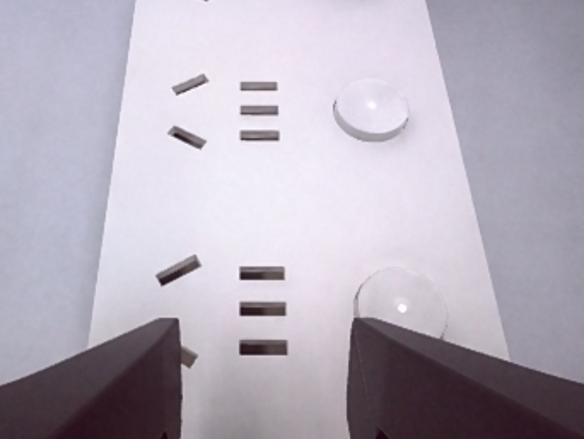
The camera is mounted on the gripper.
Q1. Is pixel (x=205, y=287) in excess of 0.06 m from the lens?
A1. yes

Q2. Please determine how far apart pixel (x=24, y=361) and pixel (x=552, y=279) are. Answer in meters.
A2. 0.118

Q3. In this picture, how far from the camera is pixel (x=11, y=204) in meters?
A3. 0.134

